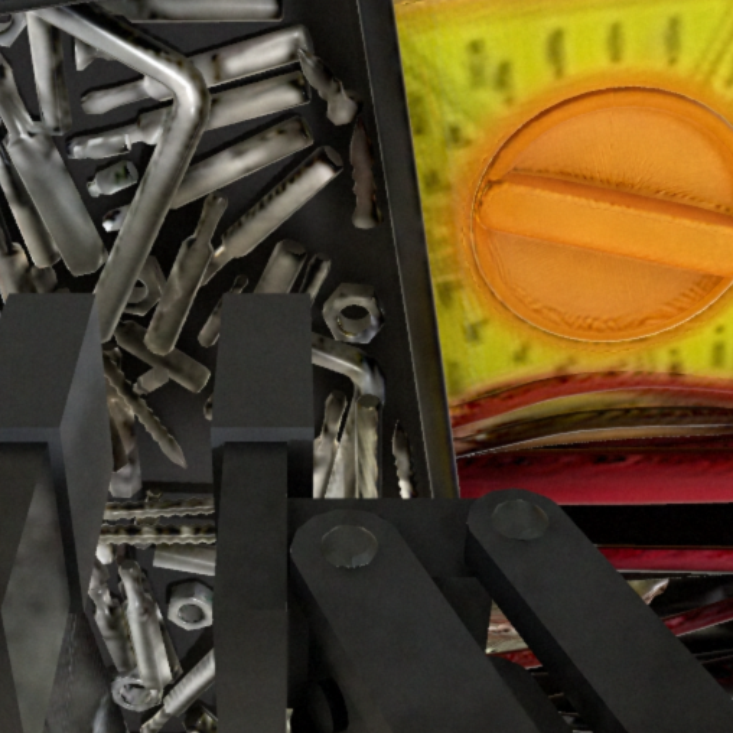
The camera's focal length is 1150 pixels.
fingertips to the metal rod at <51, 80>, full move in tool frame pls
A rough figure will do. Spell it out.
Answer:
Left one centimetre, up one centimetre and forward three centimetres
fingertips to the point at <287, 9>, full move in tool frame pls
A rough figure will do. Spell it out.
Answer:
Right one centimetre, up two centimetres and forward four centimetres
